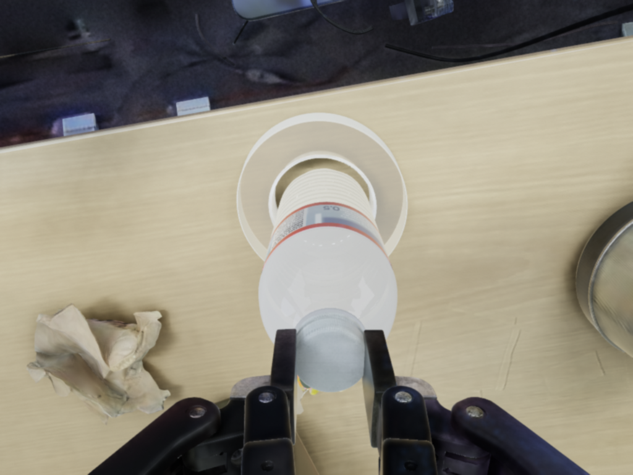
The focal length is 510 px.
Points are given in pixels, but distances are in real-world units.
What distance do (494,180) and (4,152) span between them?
1.265ft

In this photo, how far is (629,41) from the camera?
0.368 m

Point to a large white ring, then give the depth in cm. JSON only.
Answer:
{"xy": [254, 206], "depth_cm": 37.9}

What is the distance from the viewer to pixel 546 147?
15.51 inches

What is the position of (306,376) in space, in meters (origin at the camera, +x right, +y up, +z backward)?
(-0.003, -0.050, -0.183)

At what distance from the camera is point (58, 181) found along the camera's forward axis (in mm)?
404

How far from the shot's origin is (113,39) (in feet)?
3.731

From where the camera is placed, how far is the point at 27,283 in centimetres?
43.4

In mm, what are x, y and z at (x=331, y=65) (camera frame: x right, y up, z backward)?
(33, 391, -1156)

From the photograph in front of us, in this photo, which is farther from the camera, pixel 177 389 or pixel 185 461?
pixel 177 389

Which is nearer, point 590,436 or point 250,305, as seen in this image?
point 250,305

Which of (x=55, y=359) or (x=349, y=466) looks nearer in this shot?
(x=55, y=359)

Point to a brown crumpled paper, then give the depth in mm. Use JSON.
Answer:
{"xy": [111, 349], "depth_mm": 403}

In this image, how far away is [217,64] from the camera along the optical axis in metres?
1.155

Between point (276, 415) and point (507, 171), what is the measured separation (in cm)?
32.7

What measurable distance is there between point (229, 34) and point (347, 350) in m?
1.093

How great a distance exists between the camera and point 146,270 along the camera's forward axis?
1.410 feet

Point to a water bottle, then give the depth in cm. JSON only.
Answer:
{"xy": [348, 276], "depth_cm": 20.1}

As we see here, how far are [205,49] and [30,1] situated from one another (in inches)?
15.30

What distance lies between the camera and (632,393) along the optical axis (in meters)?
0.472
